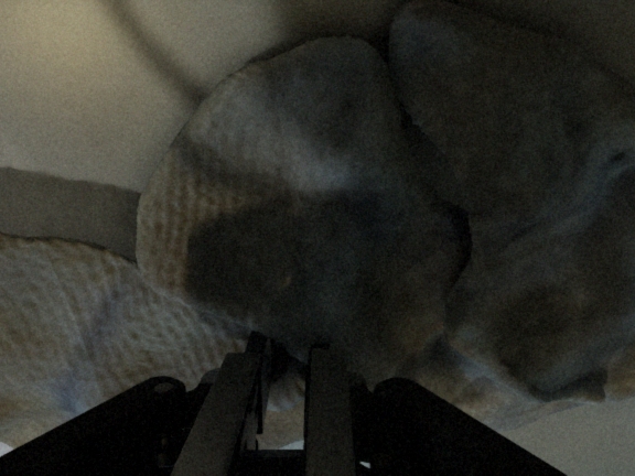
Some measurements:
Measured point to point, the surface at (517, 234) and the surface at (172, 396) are 4.1 in apart.
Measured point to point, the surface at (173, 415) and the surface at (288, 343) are 1.9 in apart.
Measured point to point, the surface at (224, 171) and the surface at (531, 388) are 5.3 in apart.
